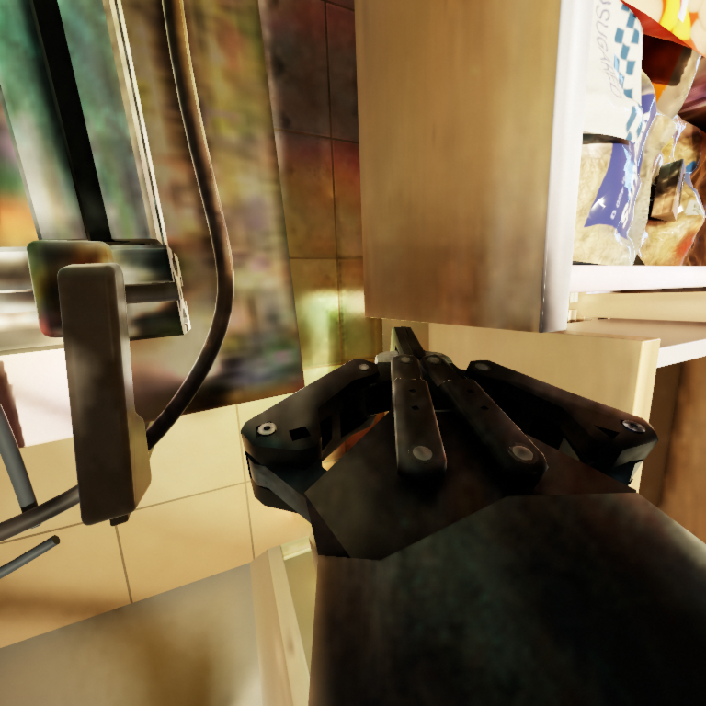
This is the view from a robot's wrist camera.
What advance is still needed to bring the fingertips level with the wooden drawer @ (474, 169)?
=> 3.3 centimeters
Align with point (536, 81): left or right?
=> Right
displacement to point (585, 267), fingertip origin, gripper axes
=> Right by 11.1 centimeters, up by 3.7 centimeters and forward by 2.1 centimeters
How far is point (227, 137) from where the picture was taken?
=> 17.1 centimeters
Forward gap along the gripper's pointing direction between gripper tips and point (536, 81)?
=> 0.9 centimeters
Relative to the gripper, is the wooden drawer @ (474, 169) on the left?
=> No
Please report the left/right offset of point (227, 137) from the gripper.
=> Left by 9.5 centimeters
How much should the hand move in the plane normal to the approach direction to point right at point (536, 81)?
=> Right by 5.2 centimeters and up by 11.8 centimeters
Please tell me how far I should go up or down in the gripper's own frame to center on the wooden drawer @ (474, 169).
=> Up by 8.7 centimeters
